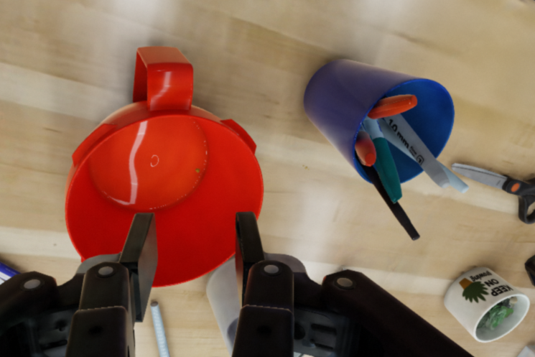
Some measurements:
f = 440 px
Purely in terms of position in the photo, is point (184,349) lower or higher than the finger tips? lower
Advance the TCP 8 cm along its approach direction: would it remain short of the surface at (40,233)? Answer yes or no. yes
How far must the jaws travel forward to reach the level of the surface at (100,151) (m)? 0.187 m
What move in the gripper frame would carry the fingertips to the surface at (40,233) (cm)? left by 13.8 cm, down by 9.9 cm, forward by 18.5 cm
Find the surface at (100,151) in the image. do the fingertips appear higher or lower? lower
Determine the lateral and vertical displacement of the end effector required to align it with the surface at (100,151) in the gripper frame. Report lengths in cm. left by 8.1 cm, down by 2.7 cm
